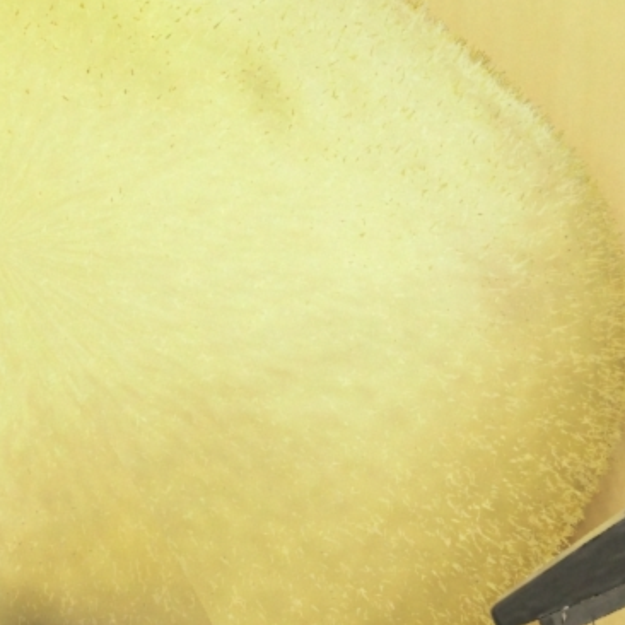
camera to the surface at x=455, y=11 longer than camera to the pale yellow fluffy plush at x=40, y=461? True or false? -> True.
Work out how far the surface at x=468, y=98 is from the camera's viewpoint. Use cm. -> Estimated at 81.0 centimetres.
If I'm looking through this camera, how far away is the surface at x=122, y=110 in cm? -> Maybe 76.6 centimetres.
